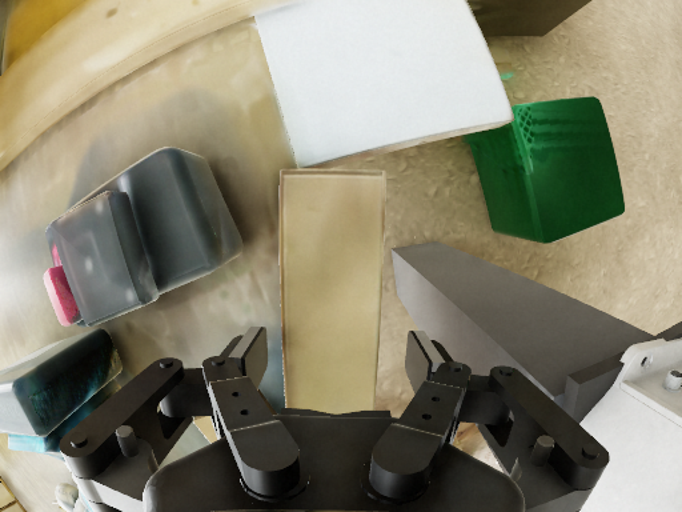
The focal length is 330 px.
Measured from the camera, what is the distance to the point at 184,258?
0.119m

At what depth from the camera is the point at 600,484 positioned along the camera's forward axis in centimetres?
12.5

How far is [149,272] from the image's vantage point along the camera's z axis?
0.119 m

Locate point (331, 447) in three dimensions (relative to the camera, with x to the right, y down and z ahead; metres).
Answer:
(-0.002, 0.045, 0.068)

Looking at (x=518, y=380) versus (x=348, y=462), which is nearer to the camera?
(x=348, y=462)

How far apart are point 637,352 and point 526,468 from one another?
0.186 metres

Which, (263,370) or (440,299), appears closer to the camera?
(263,370)

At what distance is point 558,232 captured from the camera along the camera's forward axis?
649 millimetres

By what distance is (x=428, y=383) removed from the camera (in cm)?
8.8

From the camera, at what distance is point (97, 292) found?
0.359ft

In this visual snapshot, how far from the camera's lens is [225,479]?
0.178 feet

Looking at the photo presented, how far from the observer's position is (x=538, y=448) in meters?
0.062

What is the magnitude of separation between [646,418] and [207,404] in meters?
0.247

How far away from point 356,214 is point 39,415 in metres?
0.181

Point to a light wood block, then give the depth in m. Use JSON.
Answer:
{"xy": [348, 274], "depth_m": 0.147}

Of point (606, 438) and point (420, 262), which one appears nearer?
point (606, 438)

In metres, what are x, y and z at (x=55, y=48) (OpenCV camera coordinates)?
(-0.179, -0.130, 0.117)

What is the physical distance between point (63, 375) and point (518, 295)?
1.503 ft
